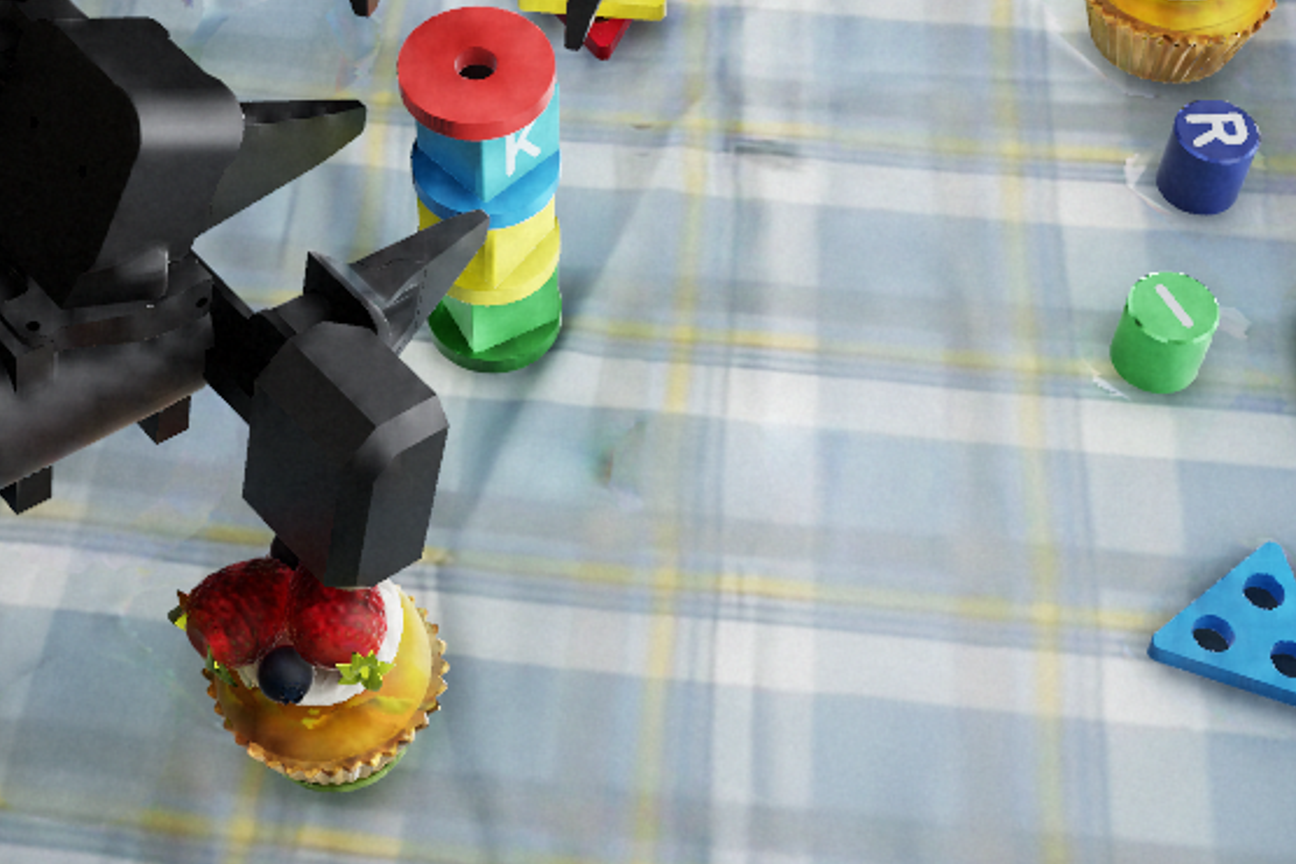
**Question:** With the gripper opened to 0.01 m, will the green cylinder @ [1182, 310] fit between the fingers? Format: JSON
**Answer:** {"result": false}

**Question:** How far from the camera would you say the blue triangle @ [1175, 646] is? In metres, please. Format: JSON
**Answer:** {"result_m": 0.591}

